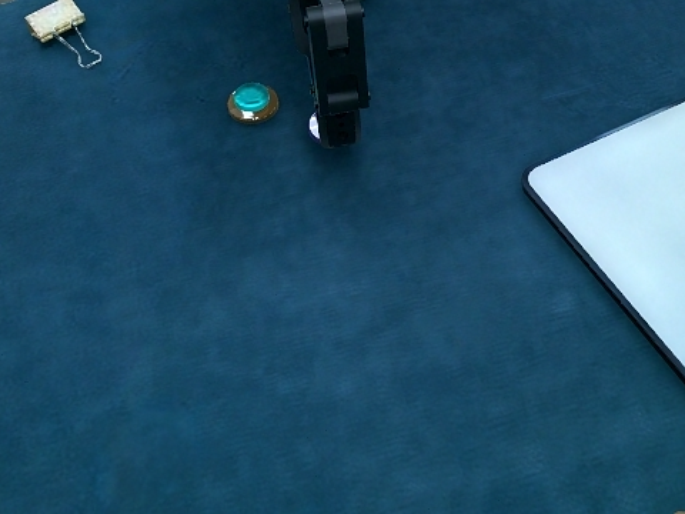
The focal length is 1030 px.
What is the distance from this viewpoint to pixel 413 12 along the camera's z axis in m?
0.66

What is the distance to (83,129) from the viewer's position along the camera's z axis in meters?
0.62

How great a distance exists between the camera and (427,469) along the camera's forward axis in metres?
0.47

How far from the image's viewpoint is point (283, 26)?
2.170 ft

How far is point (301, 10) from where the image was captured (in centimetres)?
50.7

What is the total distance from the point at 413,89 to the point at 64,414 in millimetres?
277

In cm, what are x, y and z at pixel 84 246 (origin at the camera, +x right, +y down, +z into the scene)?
(-14.0, -0.6, 56.2)

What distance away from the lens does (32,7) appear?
689 mm

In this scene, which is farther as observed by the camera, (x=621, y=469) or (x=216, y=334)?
(x=216, y=334)

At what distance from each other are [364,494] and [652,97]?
298mm

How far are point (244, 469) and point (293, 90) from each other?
249 mm

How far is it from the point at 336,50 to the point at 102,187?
0.18m

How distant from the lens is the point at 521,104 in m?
0.61

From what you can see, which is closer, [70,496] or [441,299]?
[70,496]

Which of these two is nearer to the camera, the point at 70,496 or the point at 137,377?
the point at 70,496

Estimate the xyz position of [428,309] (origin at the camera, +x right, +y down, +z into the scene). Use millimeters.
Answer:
(44, 26, 522)

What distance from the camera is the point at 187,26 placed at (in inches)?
26.27
